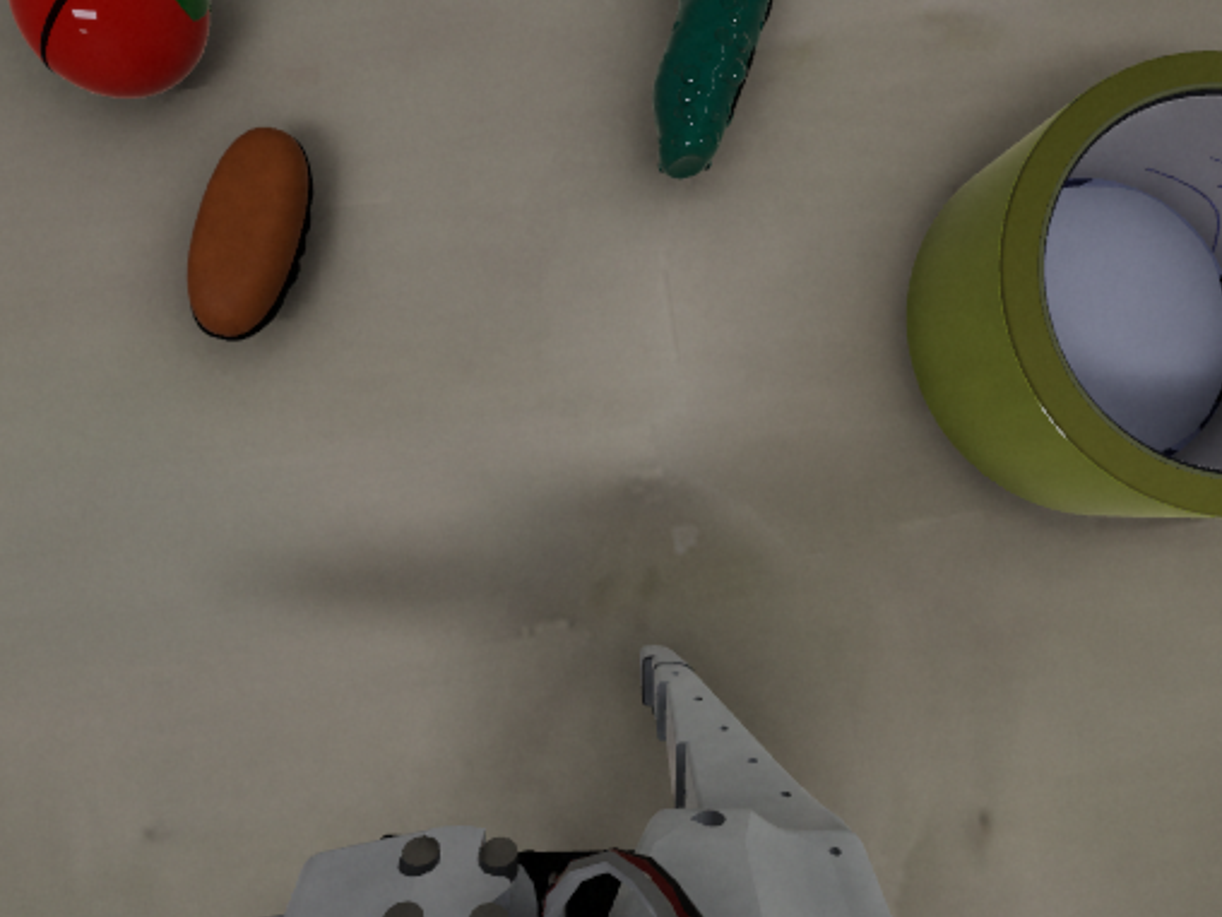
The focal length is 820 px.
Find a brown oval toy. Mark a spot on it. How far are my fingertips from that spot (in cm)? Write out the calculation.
Where the fingertips would meet: pixel (581, 660), depth ≈ 18.4 cm
Brown oval toy: pixel (229, 273), depth ≈ 18.2 cm
Ahead = object depth − fingertip depth = 18.2 − 18.4 = -0.2 cm
Right of the fingertips ≈ -7.8 cm
Down from the fingertips ≈ -8.6 cm
Distance = √(ahead² + right² + down²) = √((-0.2)² + (-7.8)² + (-8.6)²) = 11.6 cm
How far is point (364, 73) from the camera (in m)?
0.21
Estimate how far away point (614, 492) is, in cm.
20.6
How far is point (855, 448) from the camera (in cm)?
21.0
